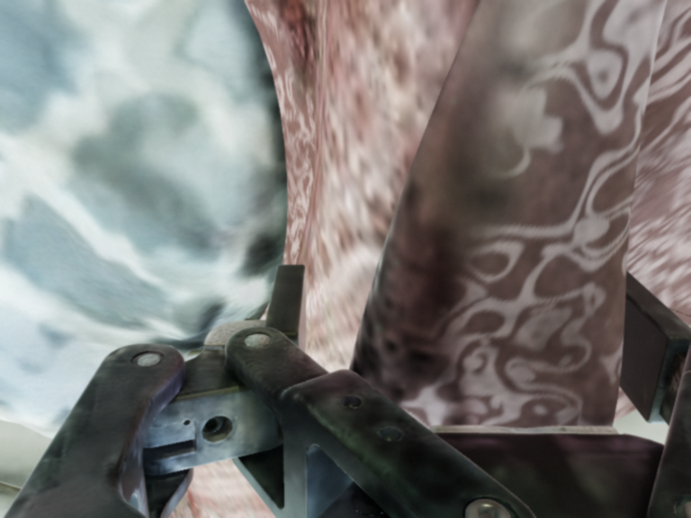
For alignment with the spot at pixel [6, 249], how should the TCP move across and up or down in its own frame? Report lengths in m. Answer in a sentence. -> In gripper coordinates, pointing the fingers straight at the spot at pixel [6, 249] calls for a shift of 0.192 m left and 0.044 m down.
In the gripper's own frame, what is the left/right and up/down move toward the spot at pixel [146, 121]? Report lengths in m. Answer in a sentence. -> The alignment correction needed for the spot at pixel [146, 121] in the tool frame is 0.105 m left and 0.026 m up.
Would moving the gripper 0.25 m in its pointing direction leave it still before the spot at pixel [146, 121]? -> No.
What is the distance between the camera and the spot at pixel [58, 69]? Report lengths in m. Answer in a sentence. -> The range from the camera to the spot at pixel [58, 69] is 0.253 m.
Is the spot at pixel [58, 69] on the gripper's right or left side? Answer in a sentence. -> Aligning the TCP with the spot at pixel [58, 69] requires a shift to the left.
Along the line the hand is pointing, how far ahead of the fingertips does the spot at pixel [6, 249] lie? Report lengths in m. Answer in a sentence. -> In the gripper's forward direction, the gap from the tips to the spot at pixel [6, 249] measures 0.144 m.
